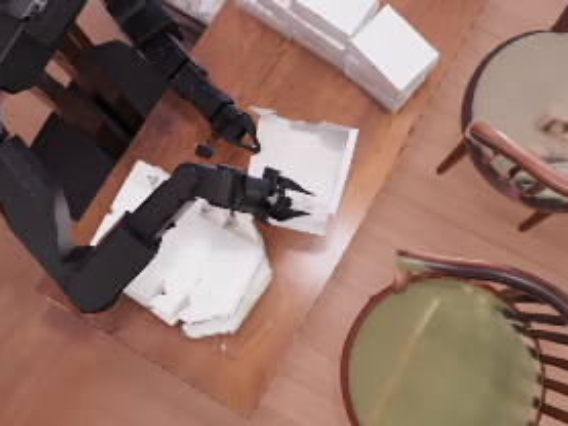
(1) Guess how far the white box located at [337, 50] is from the lens.
Solution: 1.40 m
(2) Compute the depth of point [132, 74] in camera coordinates.
Solution: 2.10 m
(3) closer one? point [193, 293] / point [72, 173]
Solution: point [193, 293]
(4) the camera and point [487, 87] less than 0.9 m apart?
Solution: no
(5) What is the direct line distance between the white box located at [337, 50] and point [487, 87]?
Solution: 0.58 m
(6) camera to point [97, 287] longer than camera to point [507, 369]?
Solution: no
